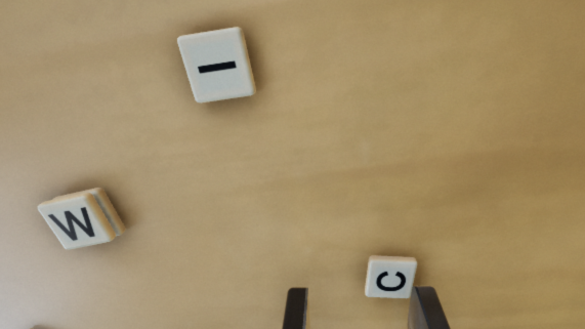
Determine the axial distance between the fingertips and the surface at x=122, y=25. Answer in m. Something like 0.020 meters.
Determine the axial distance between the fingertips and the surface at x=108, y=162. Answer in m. Something like 0.020 meters.
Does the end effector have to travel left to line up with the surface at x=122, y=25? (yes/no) Yes.
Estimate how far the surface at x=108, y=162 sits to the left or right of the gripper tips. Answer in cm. Roughly 8.7 centimeters to the left.
